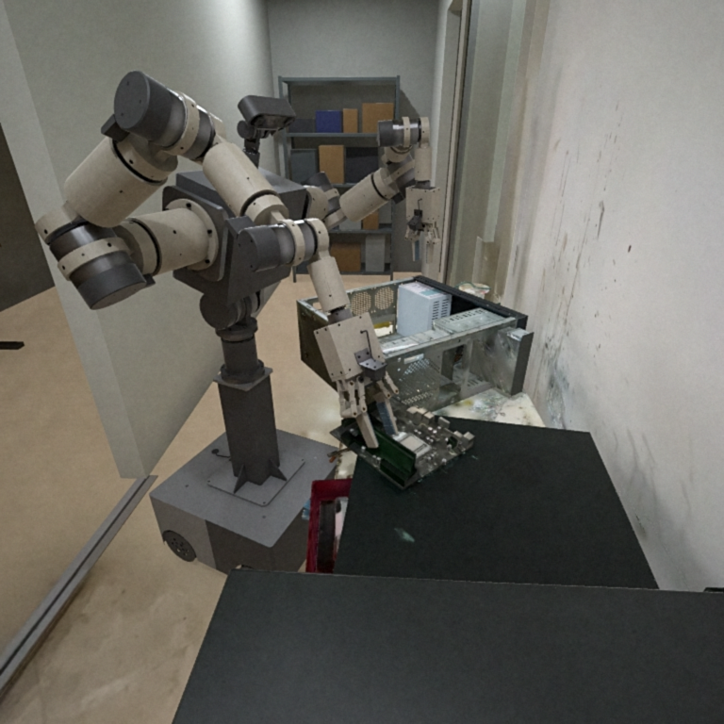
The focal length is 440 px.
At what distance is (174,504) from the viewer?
143.5cm

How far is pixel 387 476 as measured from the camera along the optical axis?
25.41 inches

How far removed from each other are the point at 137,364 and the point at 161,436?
0.411m

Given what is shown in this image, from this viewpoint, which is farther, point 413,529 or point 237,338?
point 237,338

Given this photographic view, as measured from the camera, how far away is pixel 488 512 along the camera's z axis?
607 mm

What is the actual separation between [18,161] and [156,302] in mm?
756

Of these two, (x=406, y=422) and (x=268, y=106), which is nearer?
(x=406, y=422)

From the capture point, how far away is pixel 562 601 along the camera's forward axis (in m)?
0.384

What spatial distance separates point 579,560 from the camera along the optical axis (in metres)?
0.549

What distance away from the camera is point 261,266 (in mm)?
579

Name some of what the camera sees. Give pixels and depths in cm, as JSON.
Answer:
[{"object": "grey metal computer case", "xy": [473, 320], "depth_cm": 104.1}]

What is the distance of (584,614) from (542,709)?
0.092 metres

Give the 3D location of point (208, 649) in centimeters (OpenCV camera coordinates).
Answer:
(-12.3, 23.1, 35.1)

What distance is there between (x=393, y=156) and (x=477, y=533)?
977 mm

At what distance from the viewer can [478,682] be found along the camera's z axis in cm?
32.9

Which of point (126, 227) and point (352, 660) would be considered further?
point (126, 227)

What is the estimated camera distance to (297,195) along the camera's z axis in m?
1.147

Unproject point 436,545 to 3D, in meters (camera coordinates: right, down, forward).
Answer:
(0.096, 0.234, 0.559)
